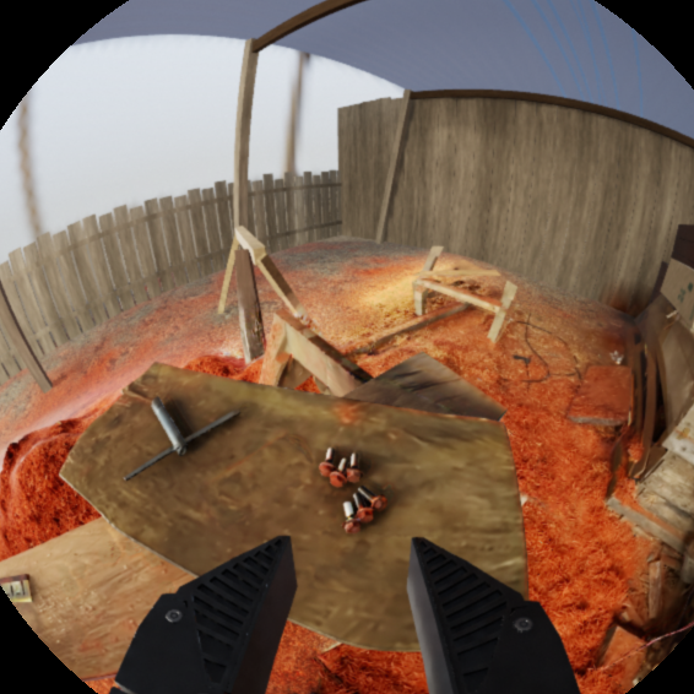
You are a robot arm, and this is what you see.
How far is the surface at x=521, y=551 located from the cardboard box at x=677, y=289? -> 144.4cm
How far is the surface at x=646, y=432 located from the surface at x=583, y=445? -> 34.0cm
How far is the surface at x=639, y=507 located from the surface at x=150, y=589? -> 137.8cm
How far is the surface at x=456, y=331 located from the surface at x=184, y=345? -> 182.7cm
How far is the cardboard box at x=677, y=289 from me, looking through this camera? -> 65.6cm
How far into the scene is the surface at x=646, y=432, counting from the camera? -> 71.5cm
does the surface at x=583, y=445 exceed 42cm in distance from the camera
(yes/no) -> Yes
